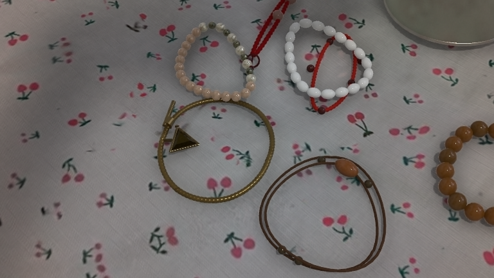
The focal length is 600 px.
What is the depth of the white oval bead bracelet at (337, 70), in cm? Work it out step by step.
Physical span ~ 6.4 cm
Endpoints: (286, 42), (365, 86)
Span in the image = sqrt((365 - 286)**2 + (86 - 42)**2) = 90 px
Depth = focal length * physical span / span in the image = 600 * 6.4 / 90 = 42.7 cm
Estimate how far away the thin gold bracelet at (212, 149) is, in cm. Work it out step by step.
Physical span ~ 7.2 cm
Endpoints: (159, 138), (270, 161)
Span in the image = sqrt((270 - 159)**2 + (161 - 138)**2) = 113 px
Depth = focal length * physical span / span in the image = 600 * 7.2 / 113 = 38.2 cm
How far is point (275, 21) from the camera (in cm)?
43.4
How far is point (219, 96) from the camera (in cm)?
39.4
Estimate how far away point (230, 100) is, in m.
0.398
